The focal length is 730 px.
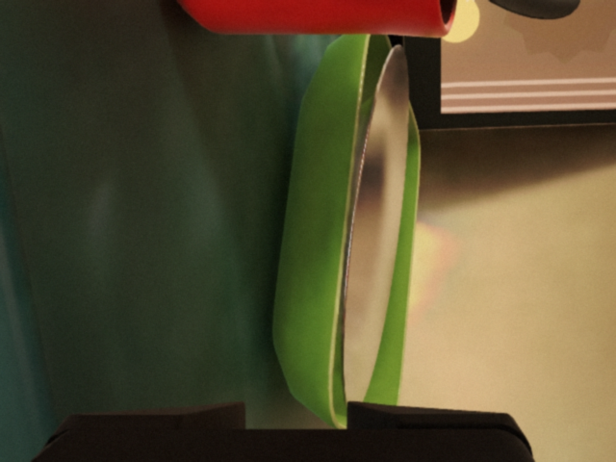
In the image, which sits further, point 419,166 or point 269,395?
point 419,166

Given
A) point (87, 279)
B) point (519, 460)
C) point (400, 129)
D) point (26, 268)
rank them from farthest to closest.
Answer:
point (400, 129)
point (87, 279)
point (26, 268)
point (519, 460)

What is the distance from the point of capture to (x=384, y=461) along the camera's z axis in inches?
3.94

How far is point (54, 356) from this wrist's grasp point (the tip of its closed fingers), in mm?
68

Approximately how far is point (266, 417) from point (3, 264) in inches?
8.29

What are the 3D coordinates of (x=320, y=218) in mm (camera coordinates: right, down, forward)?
(6, -6, 341)

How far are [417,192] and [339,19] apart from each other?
12.46 inches

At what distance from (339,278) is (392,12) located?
0.440 feet

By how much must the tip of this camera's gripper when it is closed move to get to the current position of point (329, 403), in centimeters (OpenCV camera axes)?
(1.2, 2.6, 13.7)

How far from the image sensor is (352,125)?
34.2 cm

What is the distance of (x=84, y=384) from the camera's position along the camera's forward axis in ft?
0.691

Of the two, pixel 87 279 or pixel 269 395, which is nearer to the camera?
pixel 87 279

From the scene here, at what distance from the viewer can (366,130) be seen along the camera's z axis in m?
0.331

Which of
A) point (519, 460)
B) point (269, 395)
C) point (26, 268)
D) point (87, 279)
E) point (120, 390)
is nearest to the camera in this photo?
point (519, 460)

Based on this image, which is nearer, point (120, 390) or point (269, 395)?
point (120, 390)

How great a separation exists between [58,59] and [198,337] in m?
0.129

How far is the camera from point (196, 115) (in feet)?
0.894

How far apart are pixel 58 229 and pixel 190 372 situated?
10.2 cm

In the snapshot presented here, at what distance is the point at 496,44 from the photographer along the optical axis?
0.524 meters

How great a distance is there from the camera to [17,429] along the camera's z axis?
0.198 m

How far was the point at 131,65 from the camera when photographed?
0.227 m

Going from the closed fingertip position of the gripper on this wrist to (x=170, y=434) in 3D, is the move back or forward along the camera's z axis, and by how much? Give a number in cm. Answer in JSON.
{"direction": "back", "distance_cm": 8.0}

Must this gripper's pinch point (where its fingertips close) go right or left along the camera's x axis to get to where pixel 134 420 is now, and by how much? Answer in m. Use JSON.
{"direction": "left", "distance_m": 0.023}

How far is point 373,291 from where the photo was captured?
1.618ft

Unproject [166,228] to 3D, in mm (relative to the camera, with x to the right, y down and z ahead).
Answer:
(-49, -1, 254)

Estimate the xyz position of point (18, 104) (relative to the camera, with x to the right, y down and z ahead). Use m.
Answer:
(-0.070, -0.031, 0.178)
